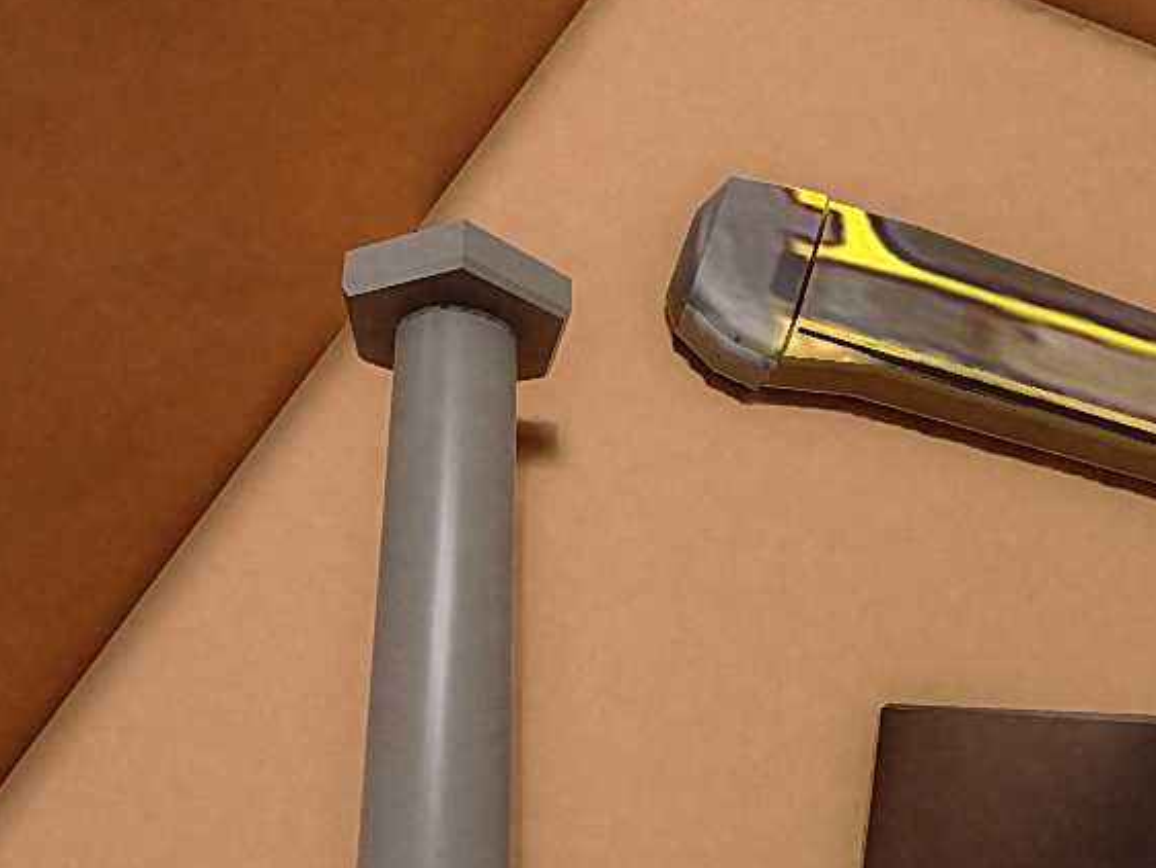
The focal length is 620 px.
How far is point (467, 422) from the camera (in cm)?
7.5
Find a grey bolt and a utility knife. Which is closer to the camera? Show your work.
Grey bolt: pixel (457, 295), depth ≈ 7.7 cm
Utility knife: pixel (871, 301), depth ≈ 11.0 cm
Compare the depths: 7.7 < 11.0
Closer to the camera: grey bolt
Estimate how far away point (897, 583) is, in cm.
11.3
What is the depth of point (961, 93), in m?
0.145
